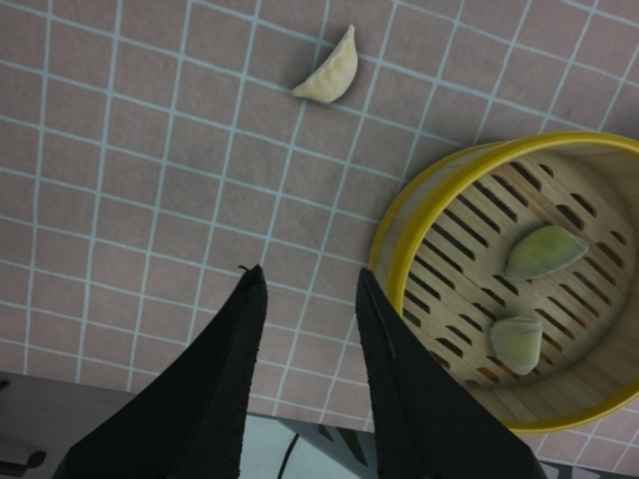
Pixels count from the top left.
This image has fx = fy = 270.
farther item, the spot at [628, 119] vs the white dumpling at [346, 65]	spot at [628, 119]
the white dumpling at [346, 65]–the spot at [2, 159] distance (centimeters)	27
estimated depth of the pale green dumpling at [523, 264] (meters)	0.20
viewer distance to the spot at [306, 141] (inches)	8
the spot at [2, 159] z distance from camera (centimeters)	21
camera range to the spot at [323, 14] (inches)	8
